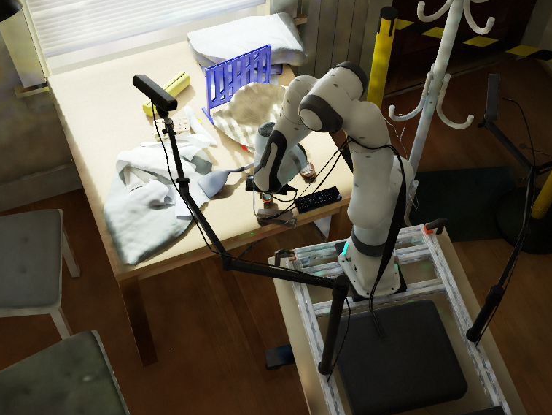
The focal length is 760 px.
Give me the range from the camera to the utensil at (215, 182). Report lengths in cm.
262

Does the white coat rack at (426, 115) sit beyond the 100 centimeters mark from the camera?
yes

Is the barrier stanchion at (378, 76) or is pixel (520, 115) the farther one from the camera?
pixel (520, 115)

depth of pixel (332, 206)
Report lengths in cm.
262

